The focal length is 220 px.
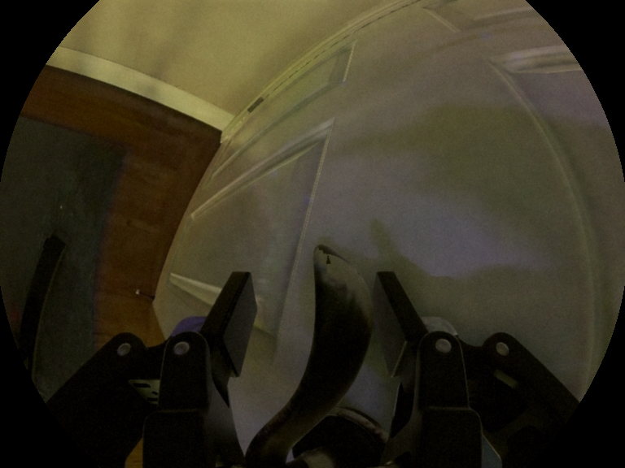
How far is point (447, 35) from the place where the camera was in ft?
0.483

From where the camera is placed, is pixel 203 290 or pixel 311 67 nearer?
pixel 203 290

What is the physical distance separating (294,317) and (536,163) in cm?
17.2

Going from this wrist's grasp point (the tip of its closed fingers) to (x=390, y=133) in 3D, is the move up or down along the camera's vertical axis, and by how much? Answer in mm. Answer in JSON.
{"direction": "up", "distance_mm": 101}

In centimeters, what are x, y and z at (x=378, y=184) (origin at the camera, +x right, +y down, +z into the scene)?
(4.3, -3.3, 13.7)

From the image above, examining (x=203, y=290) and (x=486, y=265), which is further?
(x=203, y=290)

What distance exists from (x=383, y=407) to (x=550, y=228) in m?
0.110

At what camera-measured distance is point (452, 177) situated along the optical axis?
10.0 cm

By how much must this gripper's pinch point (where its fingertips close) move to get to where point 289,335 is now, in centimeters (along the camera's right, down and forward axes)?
(-1.6, 4.5, 4.1)

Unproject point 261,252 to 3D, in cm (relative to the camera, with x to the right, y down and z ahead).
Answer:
(-4.9, 1.8, 20.4)

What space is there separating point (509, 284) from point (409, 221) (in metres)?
0.063

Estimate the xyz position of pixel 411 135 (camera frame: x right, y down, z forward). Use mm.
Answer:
(70, -70, 133)

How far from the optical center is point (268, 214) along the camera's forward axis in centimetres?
22.8

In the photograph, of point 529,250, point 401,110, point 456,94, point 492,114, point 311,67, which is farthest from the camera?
point 311,67

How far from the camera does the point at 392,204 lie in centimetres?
12.3

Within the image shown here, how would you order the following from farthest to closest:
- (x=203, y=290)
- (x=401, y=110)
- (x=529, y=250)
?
(x=203, y=290), (x=401, y=110), (x=529, y=250)

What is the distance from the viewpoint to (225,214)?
0.339 meters

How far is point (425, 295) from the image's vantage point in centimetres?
8.8

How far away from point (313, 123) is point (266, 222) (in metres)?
0.141

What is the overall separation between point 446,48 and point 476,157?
0.172 metres

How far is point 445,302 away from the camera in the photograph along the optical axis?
0.080 meters

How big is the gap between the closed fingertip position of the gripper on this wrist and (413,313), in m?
0.045

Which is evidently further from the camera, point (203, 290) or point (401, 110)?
point (203, 290)

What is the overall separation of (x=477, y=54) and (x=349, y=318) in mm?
241

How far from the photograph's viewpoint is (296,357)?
122 millimetres

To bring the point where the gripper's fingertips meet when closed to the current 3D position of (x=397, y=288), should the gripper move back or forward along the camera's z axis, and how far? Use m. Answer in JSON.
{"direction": "back", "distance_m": 0.019}

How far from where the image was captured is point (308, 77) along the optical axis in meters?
0.416
